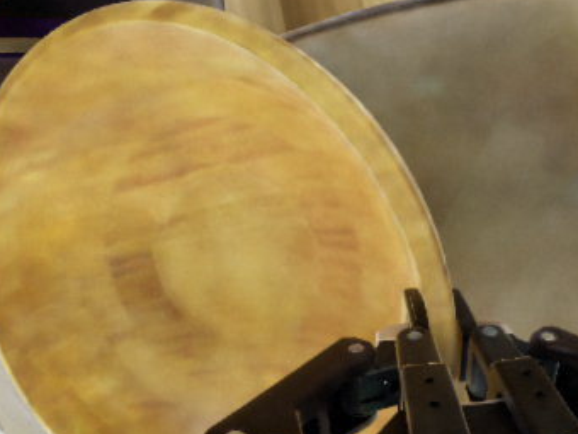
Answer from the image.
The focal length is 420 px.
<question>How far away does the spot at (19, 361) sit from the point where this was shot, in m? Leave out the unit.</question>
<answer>0.234</answer>
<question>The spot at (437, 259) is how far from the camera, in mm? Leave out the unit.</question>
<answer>115</answer>
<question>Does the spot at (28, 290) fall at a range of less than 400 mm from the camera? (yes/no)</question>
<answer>Yes.</answer>
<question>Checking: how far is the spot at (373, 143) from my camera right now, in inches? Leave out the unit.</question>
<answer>4.5</answer>
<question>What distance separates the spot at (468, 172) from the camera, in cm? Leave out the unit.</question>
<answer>25.5</answer>
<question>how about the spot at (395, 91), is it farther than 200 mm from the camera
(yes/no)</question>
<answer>Yes.</answer>
